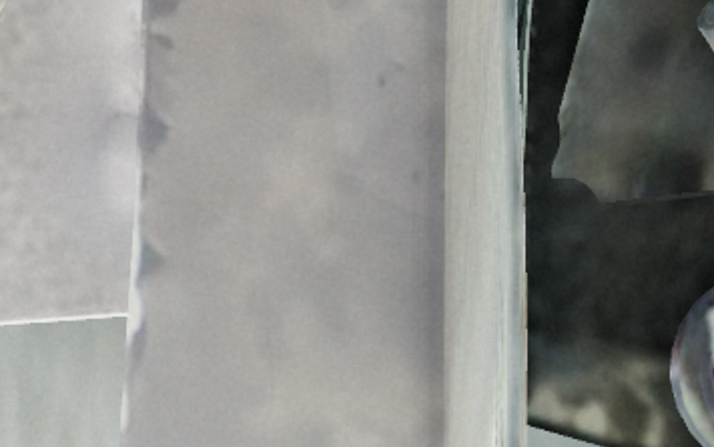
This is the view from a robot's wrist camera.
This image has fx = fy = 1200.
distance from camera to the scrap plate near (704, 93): 0.189m
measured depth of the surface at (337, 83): 0.282m
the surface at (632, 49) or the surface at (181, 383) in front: the surface at (632, 49)
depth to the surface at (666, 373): 0.196m
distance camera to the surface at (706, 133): 0.188m
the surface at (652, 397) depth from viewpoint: 0.196m
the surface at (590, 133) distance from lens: 0.194m
